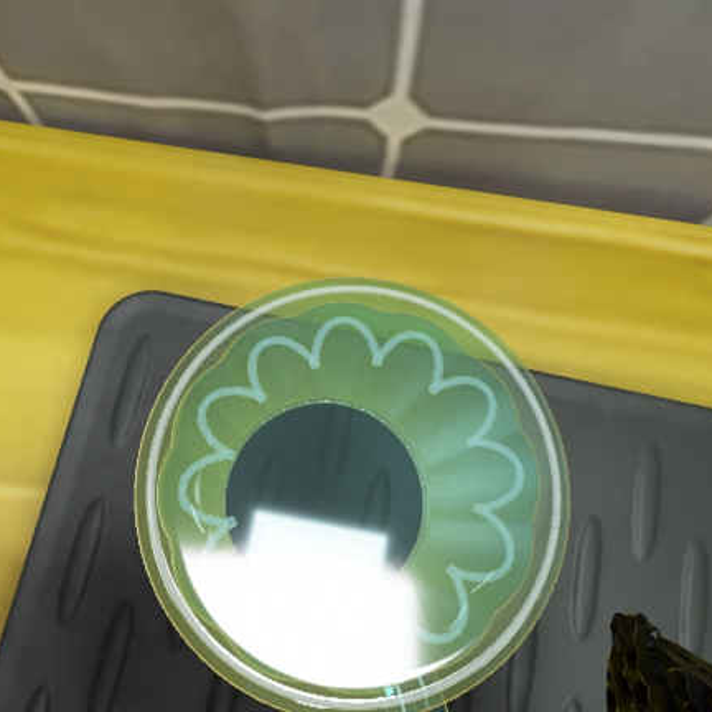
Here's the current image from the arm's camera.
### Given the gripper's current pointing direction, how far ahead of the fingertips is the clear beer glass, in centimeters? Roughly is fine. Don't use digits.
Two centimetres.

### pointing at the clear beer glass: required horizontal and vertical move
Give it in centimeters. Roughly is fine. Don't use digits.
One centimetre right; two centimetres up.

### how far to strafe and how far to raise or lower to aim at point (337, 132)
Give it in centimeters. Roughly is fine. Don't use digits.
One centimetre right; seven centimetres up.

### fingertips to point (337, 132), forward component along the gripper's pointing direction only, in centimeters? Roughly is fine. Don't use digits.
Twenty centimetres.

